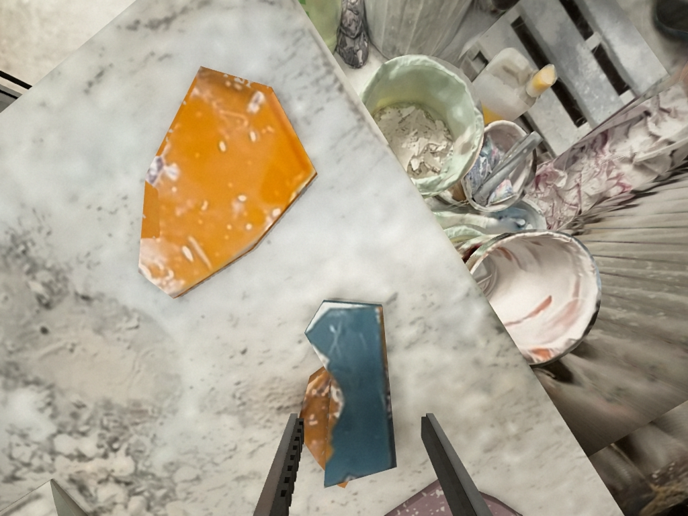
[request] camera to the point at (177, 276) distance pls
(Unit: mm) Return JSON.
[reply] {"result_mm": 127}
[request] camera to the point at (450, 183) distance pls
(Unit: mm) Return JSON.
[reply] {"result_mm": 474}
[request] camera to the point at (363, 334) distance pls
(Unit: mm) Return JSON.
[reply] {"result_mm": 122}
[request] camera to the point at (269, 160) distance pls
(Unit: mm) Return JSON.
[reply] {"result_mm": 120}
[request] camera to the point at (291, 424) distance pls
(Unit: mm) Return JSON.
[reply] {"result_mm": 97}
